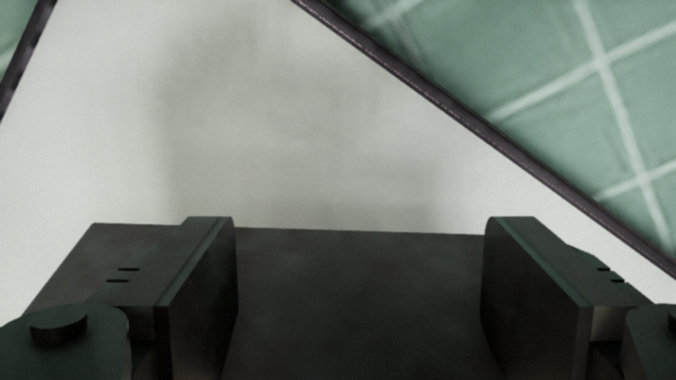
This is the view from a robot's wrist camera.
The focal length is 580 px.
distance between the surface at <206, 143> and the surface at <427, 173>	6 centimeters
greater camera distance (the surface at <388, 239>, the surface at <535, 171>)	The surface at <535, 171>
the surface at <403, 0> to the surface at <598, 163> straight line	7 centimeters
the surface at <535, 171> to the surface at <290, 182> straight line	7 centimeters
